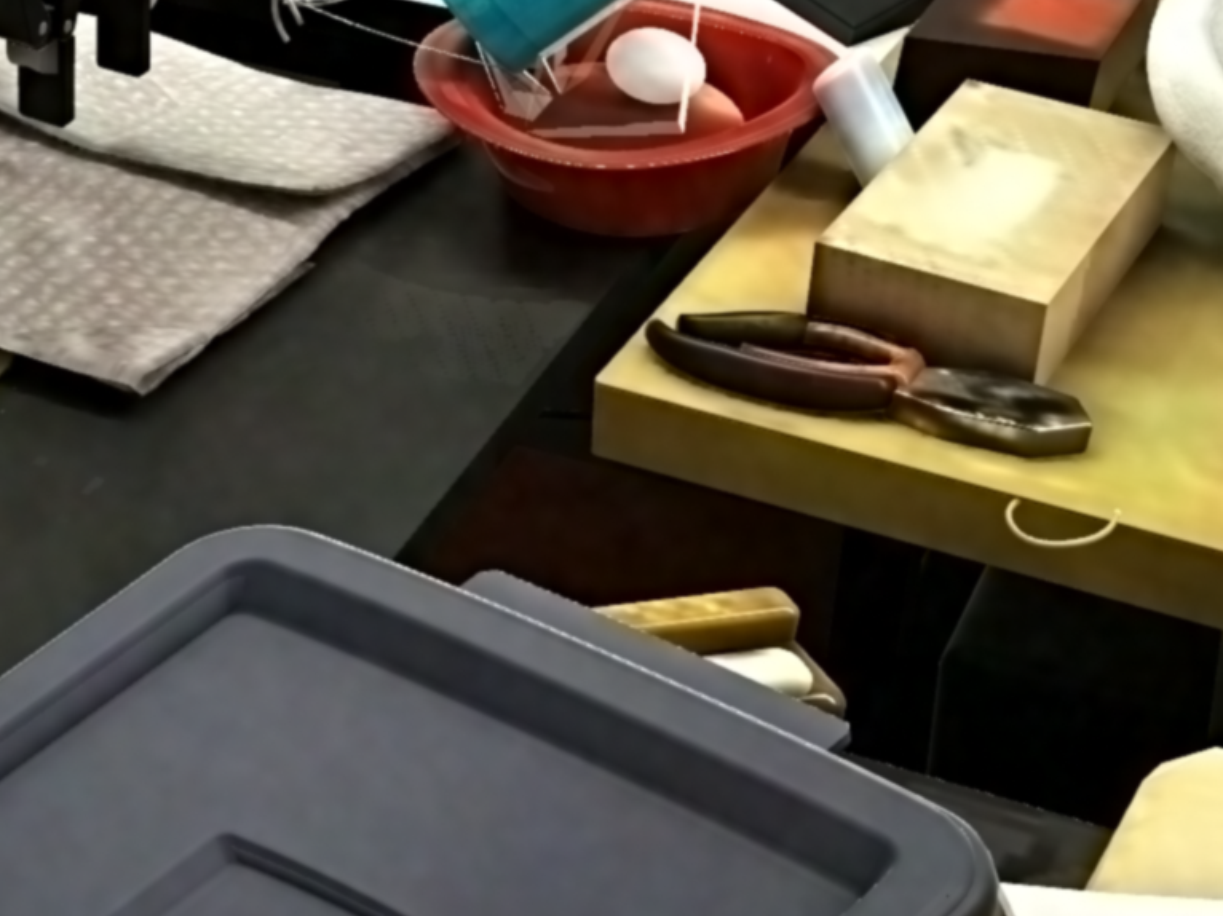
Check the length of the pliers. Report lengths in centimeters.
It measures roughly 16.1 cm.
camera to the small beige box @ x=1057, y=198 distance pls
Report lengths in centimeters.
Around 121.1 cm.
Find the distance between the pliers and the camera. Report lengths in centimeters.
118.0 cm, roughly.
